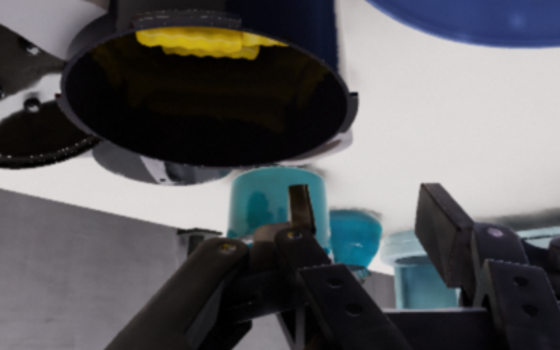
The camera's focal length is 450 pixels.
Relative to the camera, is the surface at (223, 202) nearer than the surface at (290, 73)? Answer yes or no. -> no
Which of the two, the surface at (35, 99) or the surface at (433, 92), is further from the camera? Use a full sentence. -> Comparing how far the surface at (35, 99) and the surface at (433, 92) are from the camera, the farther is the surface at (433, 92).
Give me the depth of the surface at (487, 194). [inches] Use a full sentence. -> The range from the camera to the surface at (487, 194) is 21.7 in.
